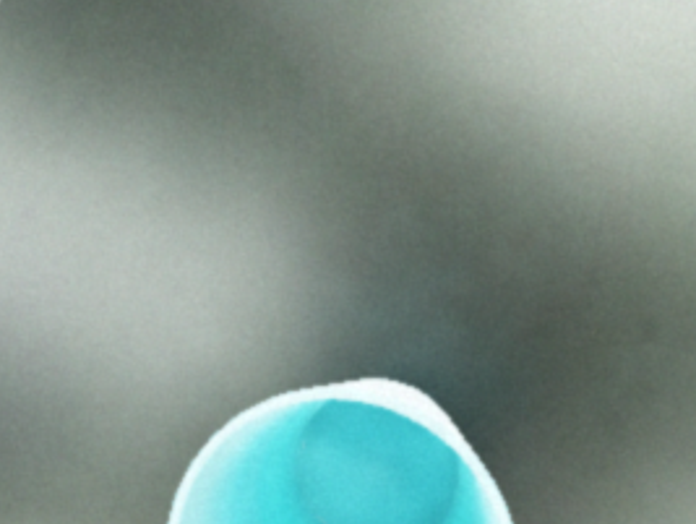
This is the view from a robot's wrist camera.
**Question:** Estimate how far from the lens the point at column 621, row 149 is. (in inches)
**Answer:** About 10 inches.

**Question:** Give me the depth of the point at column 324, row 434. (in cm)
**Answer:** Roughly 27 centimetres.

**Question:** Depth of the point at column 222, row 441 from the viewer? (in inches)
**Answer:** It's about 7 inches away.

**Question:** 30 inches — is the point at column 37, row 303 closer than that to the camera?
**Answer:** yes

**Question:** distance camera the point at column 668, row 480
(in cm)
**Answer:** Its depth is about 26 centimetres.

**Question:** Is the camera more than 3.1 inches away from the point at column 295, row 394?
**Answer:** yes

